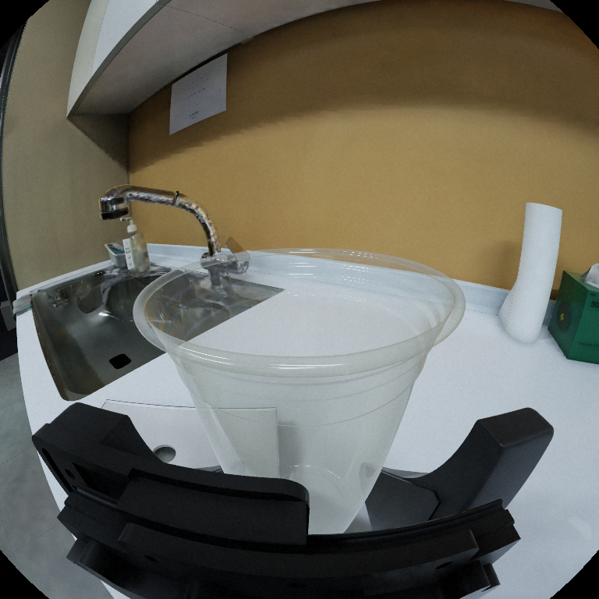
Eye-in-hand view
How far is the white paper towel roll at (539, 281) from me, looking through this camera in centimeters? 28.6
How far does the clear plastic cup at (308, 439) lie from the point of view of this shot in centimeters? 5.2
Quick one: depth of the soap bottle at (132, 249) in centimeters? 77.4
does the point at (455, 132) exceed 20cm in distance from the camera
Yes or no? Yes.
